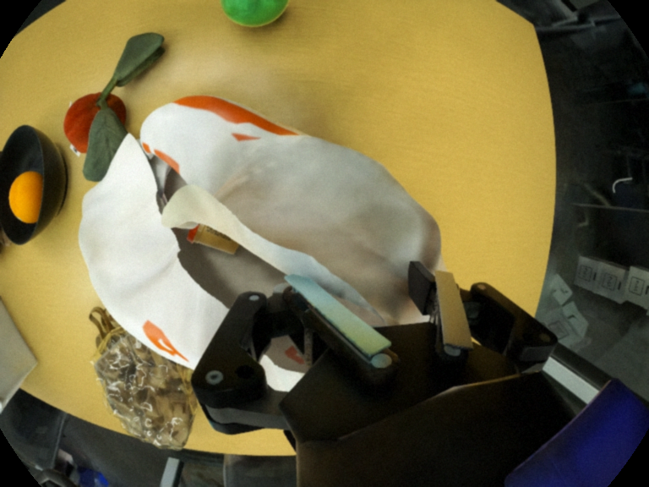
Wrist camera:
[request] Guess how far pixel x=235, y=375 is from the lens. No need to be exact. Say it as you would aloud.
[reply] seven centimetres
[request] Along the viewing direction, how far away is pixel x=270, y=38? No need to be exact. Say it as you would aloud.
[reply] twenty-five centimetres
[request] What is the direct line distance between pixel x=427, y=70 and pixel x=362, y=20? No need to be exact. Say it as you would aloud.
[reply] eleven centimetres
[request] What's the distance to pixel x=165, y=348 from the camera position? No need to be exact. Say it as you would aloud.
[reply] sixteen centimetres
